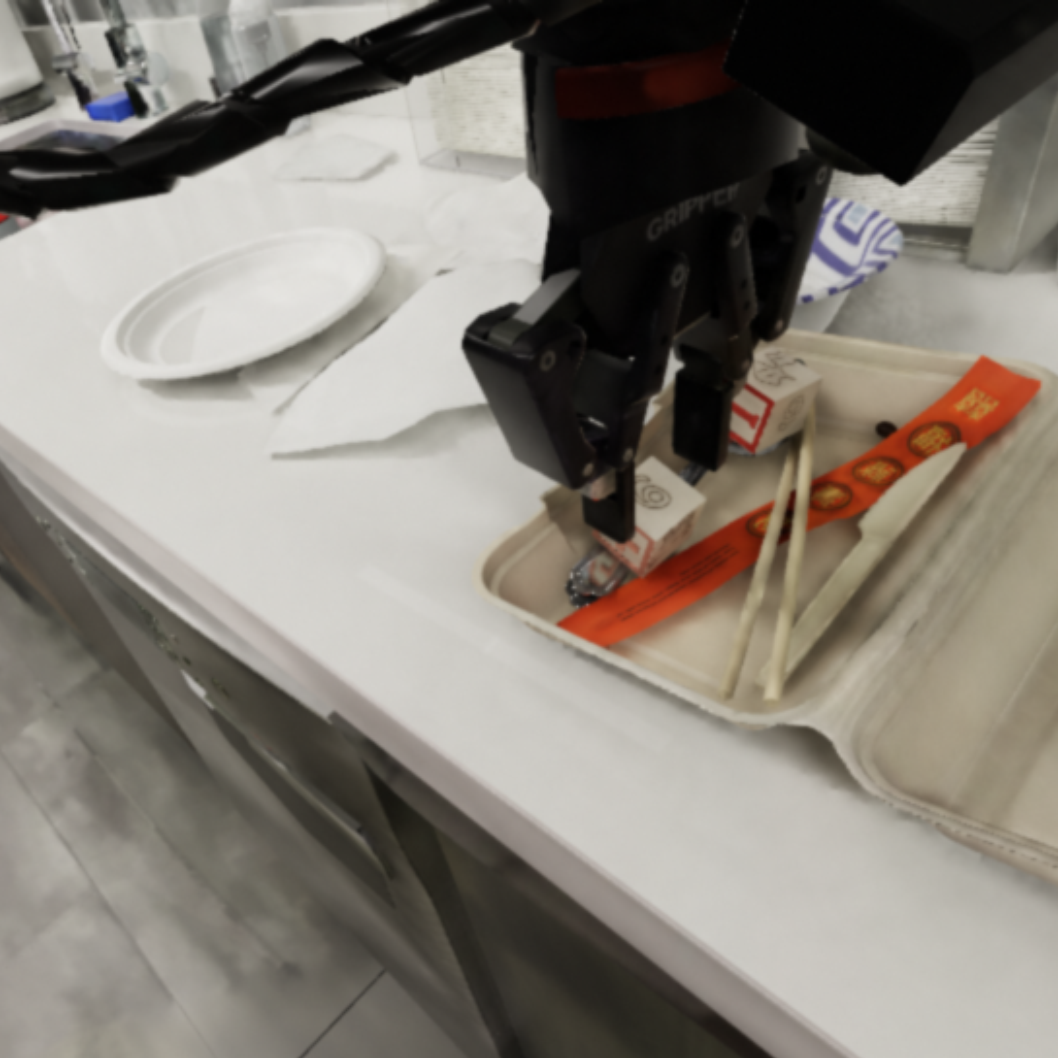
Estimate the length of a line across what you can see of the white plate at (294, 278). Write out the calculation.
Real span ≈ 22.2 cm
Edges: (104, 361), (385, 248)
Span in the image = √((385 − 104)² + (361 − 248)²) = 303 px
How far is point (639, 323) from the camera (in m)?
0.24
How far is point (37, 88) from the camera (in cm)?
146.5
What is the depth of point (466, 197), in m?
0.69
